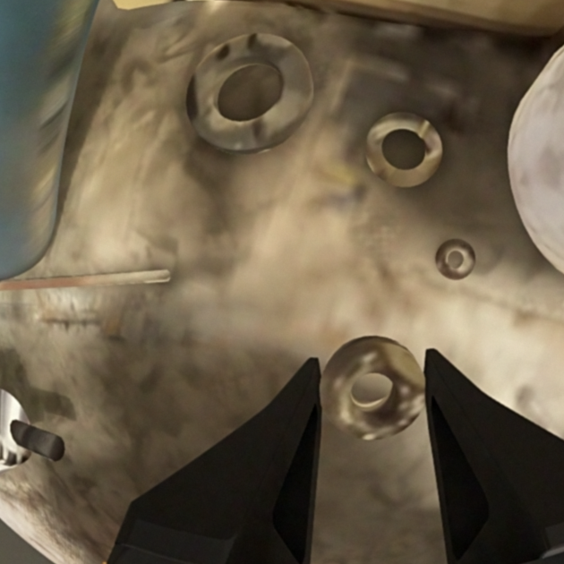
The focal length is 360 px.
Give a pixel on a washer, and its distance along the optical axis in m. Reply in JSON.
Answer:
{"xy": [428, 165], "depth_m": 0.137}

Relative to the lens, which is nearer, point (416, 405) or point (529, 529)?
point (529, 529)

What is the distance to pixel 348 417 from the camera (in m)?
0.109

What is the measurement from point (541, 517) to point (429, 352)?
0.068 metres

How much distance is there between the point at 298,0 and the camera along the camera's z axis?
139 mm

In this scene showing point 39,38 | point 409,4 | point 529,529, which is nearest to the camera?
point 529,529

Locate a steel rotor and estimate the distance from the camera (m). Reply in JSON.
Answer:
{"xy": [2, 441], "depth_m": 0.147}

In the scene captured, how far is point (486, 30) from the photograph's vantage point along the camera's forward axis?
0.122m

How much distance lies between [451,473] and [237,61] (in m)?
0.181

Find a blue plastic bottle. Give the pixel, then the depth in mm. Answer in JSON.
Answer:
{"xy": [38, 21], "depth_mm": 85}

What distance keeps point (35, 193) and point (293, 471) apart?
0.513 ft

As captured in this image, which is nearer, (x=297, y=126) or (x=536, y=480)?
(x=536, y=480)

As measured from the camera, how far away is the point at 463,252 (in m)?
0.139

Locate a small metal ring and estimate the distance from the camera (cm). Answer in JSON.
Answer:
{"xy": [343, 402], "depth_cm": 10.9}

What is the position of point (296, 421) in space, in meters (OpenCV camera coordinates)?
(0.002, 0.032, 0.079)

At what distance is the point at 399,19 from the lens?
0.130 m

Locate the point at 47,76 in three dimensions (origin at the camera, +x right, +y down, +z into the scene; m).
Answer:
(-0.098, -0.074, 0.106)

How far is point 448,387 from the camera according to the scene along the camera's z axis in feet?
0.243

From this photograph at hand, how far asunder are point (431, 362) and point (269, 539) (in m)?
0.063

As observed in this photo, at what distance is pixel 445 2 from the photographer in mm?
113

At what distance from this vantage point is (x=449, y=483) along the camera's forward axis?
0.078 m
